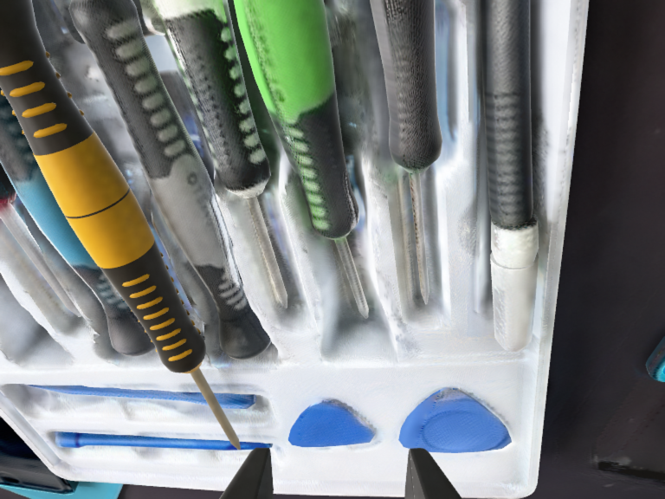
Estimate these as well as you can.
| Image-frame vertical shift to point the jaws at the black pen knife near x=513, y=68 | Up |
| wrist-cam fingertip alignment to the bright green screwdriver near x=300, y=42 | Left 7 mm, then up 74 mm |
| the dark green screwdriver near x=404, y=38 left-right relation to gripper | Right |
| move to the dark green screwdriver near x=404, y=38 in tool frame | Right 11 mm, then up 75 mm, then forward 25 mm |
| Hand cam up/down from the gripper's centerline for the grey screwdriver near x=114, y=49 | Up |
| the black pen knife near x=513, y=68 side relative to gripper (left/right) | Right |
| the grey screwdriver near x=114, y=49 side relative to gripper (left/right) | Left |
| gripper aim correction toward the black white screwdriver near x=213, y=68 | Left 24 mm, then up 69 mm |
